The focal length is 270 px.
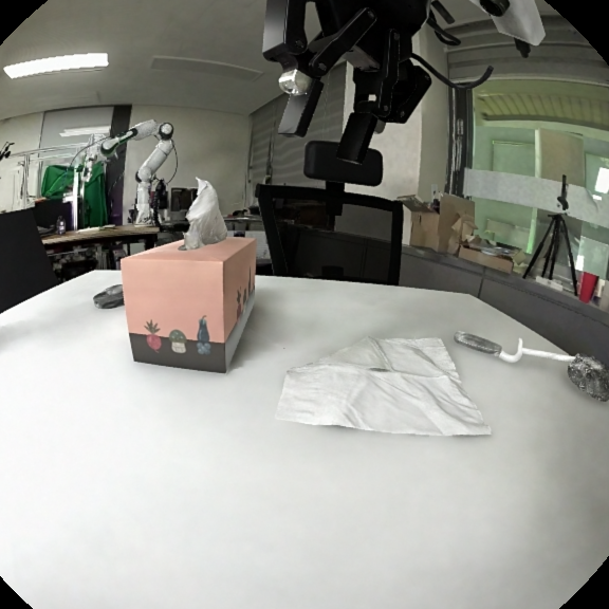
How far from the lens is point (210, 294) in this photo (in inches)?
9.84

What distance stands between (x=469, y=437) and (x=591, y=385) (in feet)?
0.887

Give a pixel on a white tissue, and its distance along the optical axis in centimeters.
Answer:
(321, 392), 25.5 centimeters

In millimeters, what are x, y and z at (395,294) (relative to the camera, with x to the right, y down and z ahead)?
(231, -26, 666)

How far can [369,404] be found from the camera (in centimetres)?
24.6

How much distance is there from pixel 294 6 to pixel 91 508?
12.32 inches

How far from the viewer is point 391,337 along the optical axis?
41.0cm

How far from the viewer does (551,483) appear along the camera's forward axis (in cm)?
13.2

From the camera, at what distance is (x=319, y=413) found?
0.751 ft

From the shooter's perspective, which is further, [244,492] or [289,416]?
[289,416]

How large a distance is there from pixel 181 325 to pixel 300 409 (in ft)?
0.476

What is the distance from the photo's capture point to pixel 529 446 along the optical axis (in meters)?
0.180

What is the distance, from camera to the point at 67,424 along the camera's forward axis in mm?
158

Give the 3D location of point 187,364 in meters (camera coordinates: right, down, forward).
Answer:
(-0.127, 0.065, 0.274)

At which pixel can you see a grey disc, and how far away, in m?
(103, 301), 0.396 m

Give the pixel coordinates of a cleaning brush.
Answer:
(580, 366)

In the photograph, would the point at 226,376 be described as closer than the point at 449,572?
No

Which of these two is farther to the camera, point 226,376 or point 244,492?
point 226,376

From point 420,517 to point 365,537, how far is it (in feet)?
0.137

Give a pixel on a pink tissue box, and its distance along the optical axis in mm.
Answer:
(203, 293), 249 mm

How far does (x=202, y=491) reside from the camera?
142 millimetres
